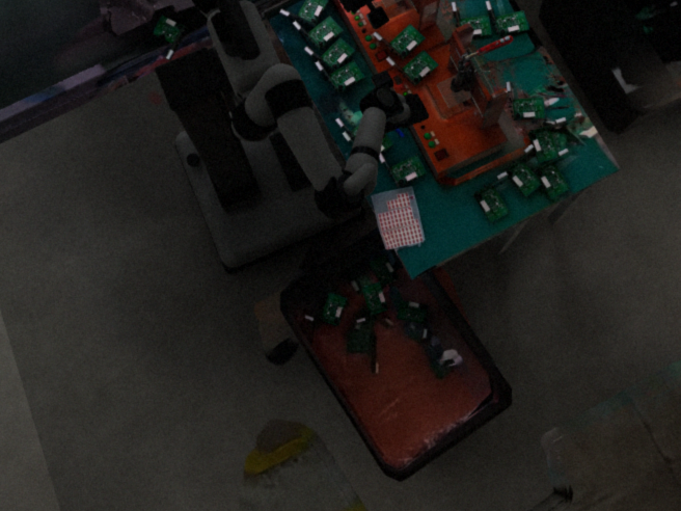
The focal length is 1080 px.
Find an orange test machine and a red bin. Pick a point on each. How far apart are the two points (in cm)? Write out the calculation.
Orange test machine: at (445, 99), depth ≈ 266.6 cm
Red bin: at (383, 380), depth ≈ 317.3 cm
Gap across the image ≈ 81.5 cm
Depth gap = 317.3 - 266.6 = 50.7 cm
Distance = √(gap across the image² + depth gap²) = √(81.5² + 50.7²) = 96.0 cm
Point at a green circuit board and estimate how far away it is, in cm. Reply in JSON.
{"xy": [410, 43], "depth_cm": 281.7}
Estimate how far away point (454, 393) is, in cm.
314.8
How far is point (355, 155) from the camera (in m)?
2.28
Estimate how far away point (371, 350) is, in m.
3.20
